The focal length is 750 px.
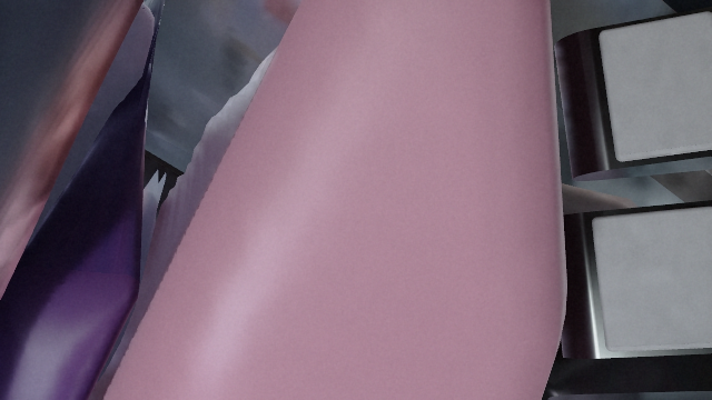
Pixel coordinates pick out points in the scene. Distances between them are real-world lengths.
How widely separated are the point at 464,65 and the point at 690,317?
2.66 inches

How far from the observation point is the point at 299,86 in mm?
117

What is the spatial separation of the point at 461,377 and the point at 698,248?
54 mm

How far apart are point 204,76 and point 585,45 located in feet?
1.03

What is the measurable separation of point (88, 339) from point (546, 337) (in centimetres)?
12.3

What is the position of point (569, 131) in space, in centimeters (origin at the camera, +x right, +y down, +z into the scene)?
(4.4, -1.4, 15.4)

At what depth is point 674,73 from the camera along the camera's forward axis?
0.467 feet

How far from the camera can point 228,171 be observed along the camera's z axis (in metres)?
0.12

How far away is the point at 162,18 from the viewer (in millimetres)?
384

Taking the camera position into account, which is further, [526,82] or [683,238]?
[683,238]

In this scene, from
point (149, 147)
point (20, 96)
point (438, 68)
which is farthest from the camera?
point (149, 147)

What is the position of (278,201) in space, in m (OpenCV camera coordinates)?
(-0.012, 0.000, 0.117)

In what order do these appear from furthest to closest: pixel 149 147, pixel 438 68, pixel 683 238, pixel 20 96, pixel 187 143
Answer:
pixel 149 147
pixel 187 143
pixel 20 96
pixel 683 238
pixel 438 68

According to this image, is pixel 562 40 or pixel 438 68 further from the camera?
pixel 562 40

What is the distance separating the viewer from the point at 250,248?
0.388ft

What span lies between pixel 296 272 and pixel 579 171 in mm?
66

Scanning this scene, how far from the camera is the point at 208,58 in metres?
0.41

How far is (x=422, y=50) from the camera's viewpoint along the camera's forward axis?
0.11 meters

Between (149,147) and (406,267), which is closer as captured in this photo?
(406,267)

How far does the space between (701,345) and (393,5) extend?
85 mm

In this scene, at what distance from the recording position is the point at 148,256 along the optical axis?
398 mm

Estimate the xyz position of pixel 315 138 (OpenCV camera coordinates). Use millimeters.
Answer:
(-6, -9, 116)

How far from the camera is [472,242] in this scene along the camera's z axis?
11.8cm
